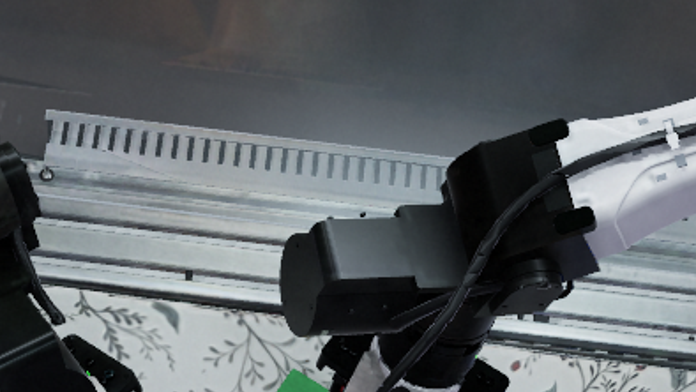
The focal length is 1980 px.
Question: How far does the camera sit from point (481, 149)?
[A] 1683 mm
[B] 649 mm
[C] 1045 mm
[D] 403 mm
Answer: [C] 1045 mm

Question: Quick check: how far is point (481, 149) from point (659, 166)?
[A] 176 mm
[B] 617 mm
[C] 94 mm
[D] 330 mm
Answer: [C] 94 mm

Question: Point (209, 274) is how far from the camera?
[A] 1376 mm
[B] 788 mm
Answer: [A] 1376 mm

